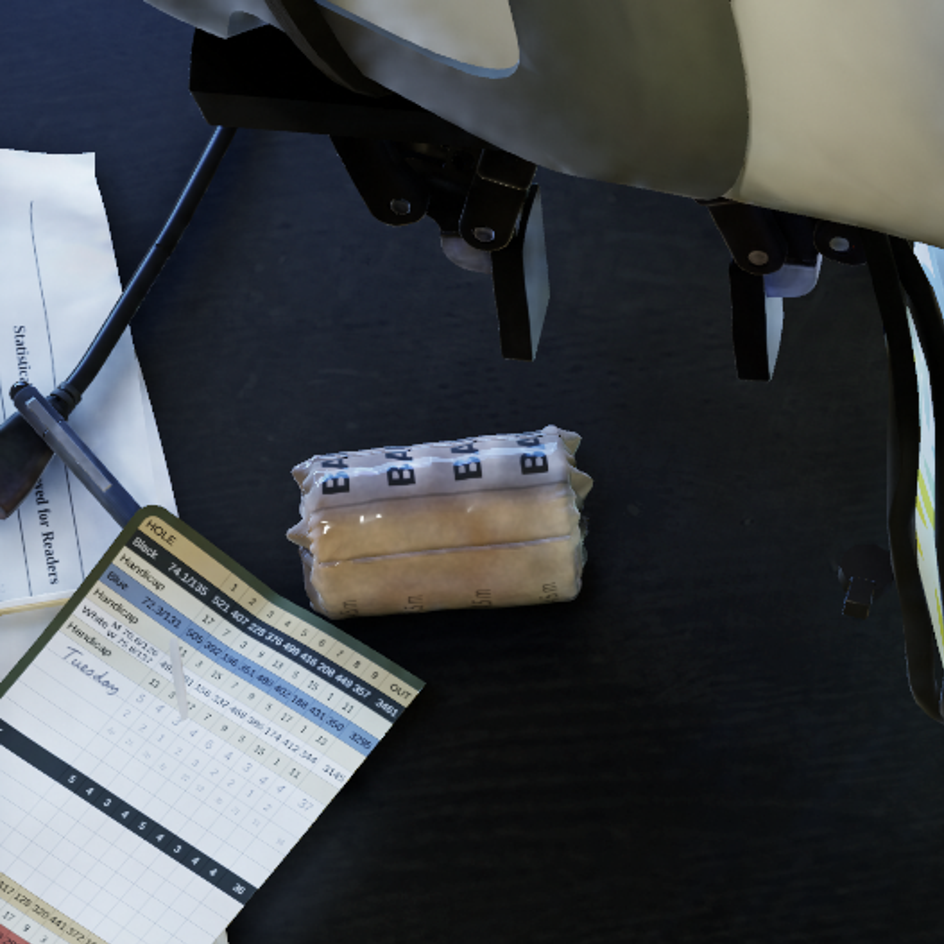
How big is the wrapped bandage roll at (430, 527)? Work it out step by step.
True span ≈ 8.3 cm
Edges: (292, 542), (582, 511)
Apparent span = √((582 - 292)² + (542 - 511)²) = 292 px
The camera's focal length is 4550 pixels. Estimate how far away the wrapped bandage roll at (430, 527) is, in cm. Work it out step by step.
Distance from the camera = focal length × true span / apparent span = 4550 × 8.3 / 292 = 129.3 cm
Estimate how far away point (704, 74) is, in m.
0.572
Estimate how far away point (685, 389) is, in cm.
137.4
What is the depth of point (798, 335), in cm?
138.4
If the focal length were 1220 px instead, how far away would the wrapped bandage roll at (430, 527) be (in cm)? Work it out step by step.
Distance from the camera = focal length × true span / apparent span = 1220 × 8.3 / 292 = 34.7 cm
